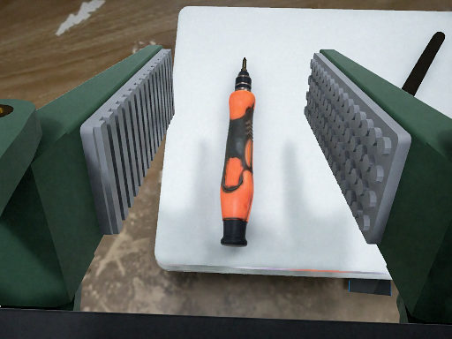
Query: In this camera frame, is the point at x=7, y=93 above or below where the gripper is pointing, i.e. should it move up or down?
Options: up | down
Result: down
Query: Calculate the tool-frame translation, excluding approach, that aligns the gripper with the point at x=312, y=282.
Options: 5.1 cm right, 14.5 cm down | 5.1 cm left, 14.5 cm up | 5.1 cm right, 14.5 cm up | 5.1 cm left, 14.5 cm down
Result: 5.1 cm right, 14.5 cm down
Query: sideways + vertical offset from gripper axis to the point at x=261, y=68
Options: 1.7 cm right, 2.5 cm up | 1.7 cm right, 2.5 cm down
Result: 1.7 cm right, 2.5 cm down
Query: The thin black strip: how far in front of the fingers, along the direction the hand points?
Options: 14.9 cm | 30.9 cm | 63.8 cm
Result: 14.9 cm
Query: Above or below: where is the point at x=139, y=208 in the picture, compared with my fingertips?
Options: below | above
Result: below
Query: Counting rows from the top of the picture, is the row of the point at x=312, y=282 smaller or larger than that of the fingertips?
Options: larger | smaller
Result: larger
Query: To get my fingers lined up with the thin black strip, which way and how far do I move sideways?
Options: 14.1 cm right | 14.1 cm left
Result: 14.1 cm right
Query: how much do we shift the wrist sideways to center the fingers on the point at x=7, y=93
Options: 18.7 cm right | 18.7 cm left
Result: 18.7 cm left
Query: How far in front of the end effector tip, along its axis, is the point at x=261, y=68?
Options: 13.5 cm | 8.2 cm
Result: 13.5 cm
